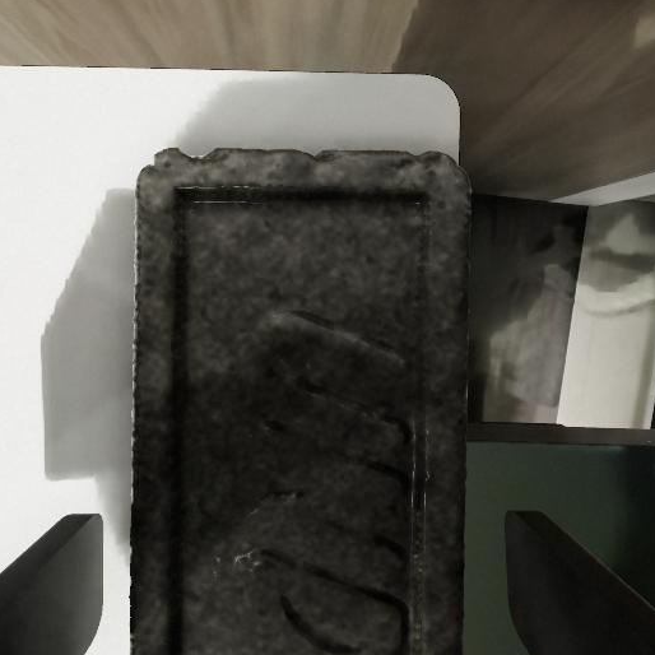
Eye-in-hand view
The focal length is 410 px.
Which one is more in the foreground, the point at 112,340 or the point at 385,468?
point at 385,468
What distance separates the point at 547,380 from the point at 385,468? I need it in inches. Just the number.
39.7
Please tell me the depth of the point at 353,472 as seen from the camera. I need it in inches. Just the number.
2.5
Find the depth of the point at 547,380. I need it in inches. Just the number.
37.3
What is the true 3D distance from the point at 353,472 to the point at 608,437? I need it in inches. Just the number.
5.4
